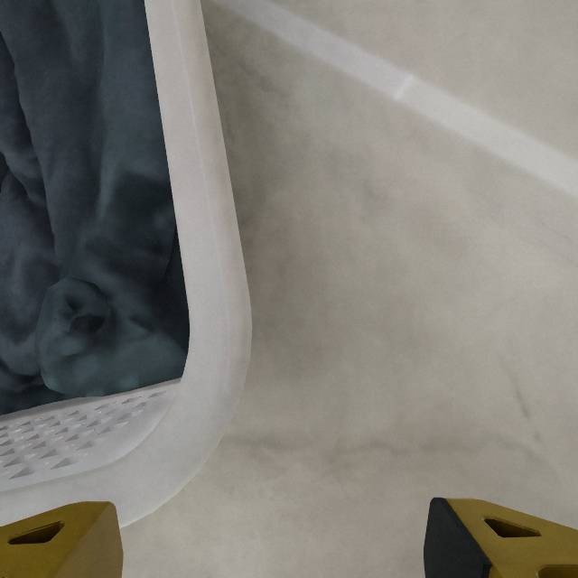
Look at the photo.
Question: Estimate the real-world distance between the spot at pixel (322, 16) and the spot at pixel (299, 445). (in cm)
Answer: 17.2

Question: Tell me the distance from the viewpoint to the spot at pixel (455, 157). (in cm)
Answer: 23.1

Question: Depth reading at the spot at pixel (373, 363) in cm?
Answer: 22.3

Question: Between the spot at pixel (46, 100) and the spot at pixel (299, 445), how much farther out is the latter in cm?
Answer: 3.0

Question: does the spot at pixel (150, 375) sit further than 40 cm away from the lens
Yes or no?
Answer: No.

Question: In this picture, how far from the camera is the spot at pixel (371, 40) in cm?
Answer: 24.8

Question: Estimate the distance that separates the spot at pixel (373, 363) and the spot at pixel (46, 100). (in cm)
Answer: 14.0

